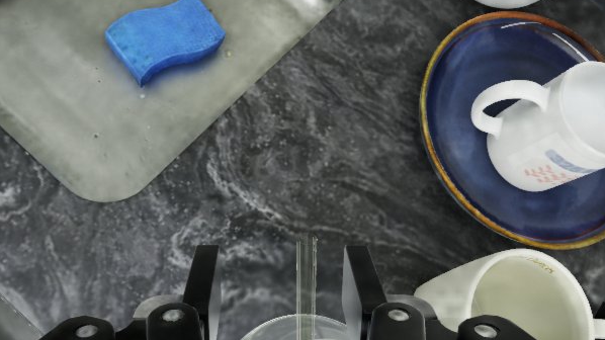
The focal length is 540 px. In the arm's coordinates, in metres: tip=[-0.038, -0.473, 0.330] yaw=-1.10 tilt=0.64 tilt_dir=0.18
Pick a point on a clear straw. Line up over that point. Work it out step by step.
Clear straw: pixel (304, 247)
Going straight down, the gripper lands at: (207, 307)
Gap right in the picture ≈ 0.031 m
Gap up in the picture ≈ 0.021 m
Picture right, in the arm's axes = (cos(yaw), sin(yaw)) = (cos(-1.10), sin(-1.10)) = (0.454, -0.891)
Picture up, in the arm's axes = (-sin(yaw), cos(yaw)) = (0.891, 0.454)
Move = gap right × picture right + gap up × picture up = 0.031 × (0.454, -0.891) + 0.021 × (0.891, 0.454) = (0.033, -0.018) m
Target = tip + move = (-0.038, -0.473) + (0.033, -0.018) = (-0.005, -0.491) m
Length of the move = √(0.033² + (-0.018)²) = 0.038 m
Lined up already (within 0.02 m)? 0.038 ≥ 0.02, so no
